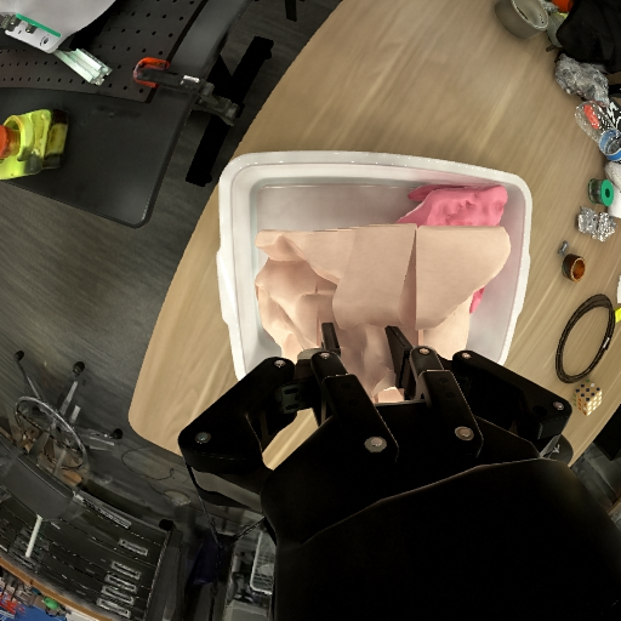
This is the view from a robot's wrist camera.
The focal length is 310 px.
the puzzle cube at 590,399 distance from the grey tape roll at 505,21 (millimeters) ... 771
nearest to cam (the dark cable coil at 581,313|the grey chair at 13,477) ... dark cable coil
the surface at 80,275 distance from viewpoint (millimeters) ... 1078
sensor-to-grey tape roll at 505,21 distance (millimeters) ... 259
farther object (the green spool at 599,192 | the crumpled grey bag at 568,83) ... green spool
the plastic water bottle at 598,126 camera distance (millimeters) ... 285
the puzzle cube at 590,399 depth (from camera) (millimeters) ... 477
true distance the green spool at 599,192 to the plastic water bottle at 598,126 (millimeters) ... 119
